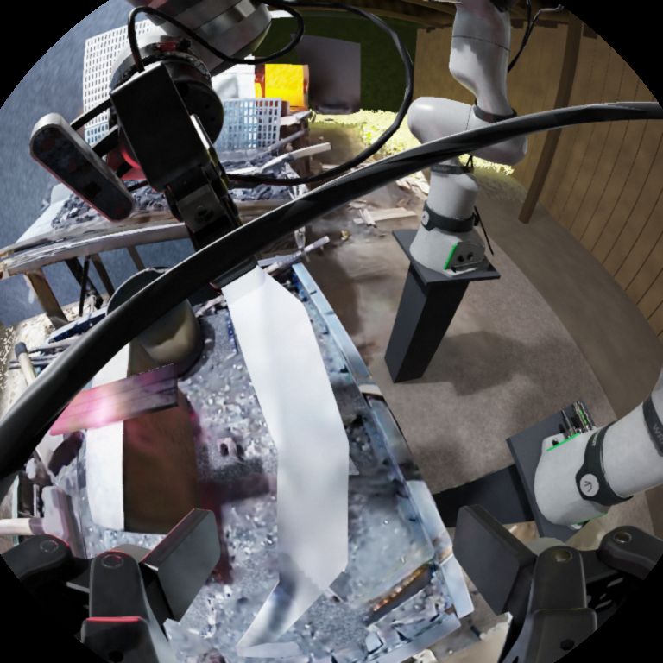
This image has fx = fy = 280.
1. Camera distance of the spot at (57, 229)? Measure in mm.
546 millimeters
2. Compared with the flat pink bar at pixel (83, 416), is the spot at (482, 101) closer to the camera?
no
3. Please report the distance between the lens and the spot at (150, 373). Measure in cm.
32 centimeters
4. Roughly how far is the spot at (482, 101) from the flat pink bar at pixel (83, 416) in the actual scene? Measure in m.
0.82 meters
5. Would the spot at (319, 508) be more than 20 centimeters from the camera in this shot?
no
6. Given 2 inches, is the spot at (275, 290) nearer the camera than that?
no
